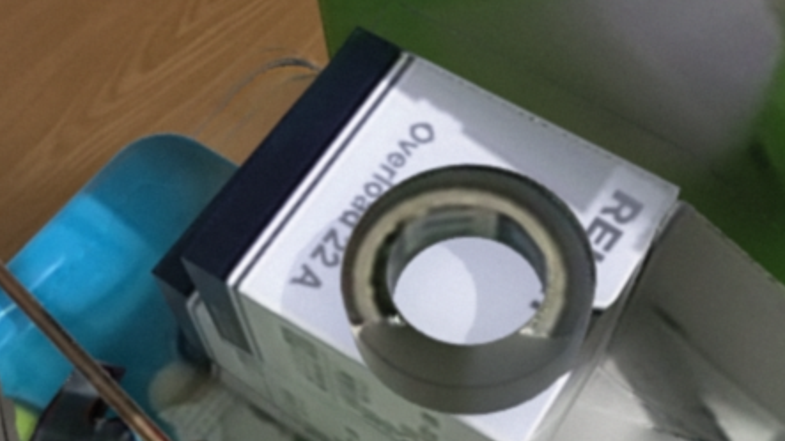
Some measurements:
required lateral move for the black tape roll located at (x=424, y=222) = left
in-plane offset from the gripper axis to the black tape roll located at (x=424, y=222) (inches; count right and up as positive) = [-1, -2]
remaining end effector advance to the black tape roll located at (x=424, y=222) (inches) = 6
